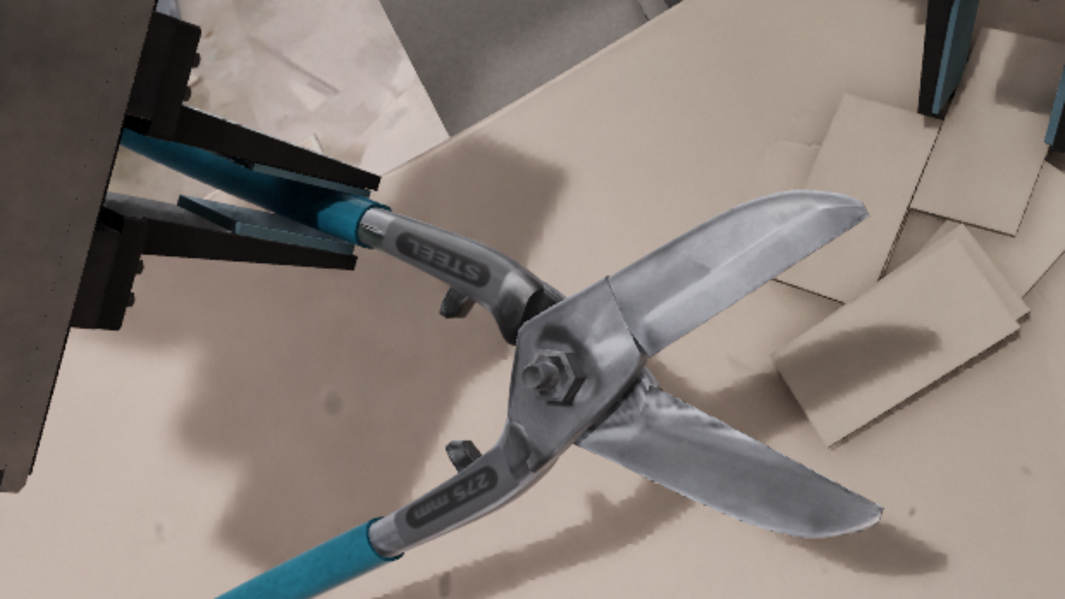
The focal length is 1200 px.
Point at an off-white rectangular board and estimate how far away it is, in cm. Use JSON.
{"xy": [1009, 162], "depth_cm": 39.8}
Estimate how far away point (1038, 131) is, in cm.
39.8
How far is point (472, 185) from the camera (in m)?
0.451
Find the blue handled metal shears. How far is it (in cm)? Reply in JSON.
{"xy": [678, 446], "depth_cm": 29.1}
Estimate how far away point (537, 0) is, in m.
0.926
